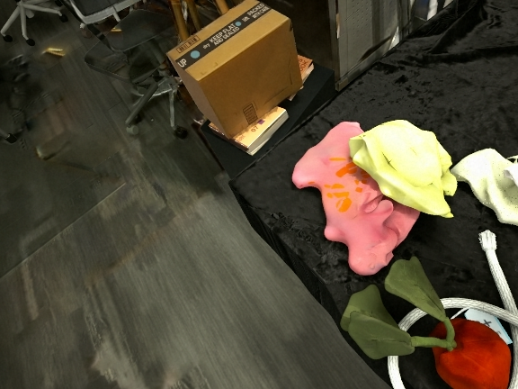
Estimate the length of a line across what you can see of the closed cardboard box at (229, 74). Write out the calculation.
Actual size ≈ 37.8 cm
Opposite edges: (193, 99), (293, 31)
Size in pixels = √((293 − 193)² + (99 − 31)²) = 121 px
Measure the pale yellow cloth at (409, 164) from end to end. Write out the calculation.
Actual size ≈ 16.7 cm
Opposite edges: (350, 138), (456, 185)
Size in pixels = √((456 − 350)² + (185 − 138)²) = 116 px
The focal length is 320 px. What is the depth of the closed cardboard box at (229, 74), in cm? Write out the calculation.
Depth = focal length × actual size / size in pixels = 320 × 37.8 / 121 = 100.0 cm
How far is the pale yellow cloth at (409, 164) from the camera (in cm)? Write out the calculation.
Depth = focal length × actual size / size in pixels = 320 × 16.7 / 116 = 46.1 cm
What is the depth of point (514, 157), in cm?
49.9
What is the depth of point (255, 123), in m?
1.131
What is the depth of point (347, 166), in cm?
52.3
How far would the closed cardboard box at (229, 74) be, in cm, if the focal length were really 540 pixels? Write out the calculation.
Depth = focal length × actual size / size in pixels = 540 × 37.8 / 121 = 168.7 cm
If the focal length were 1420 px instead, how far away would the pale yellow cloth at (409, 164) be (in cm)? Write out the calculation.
Depth = focal length × actual size / size in pixels = 1420 × 16.7 / 116 = 204.4 cm
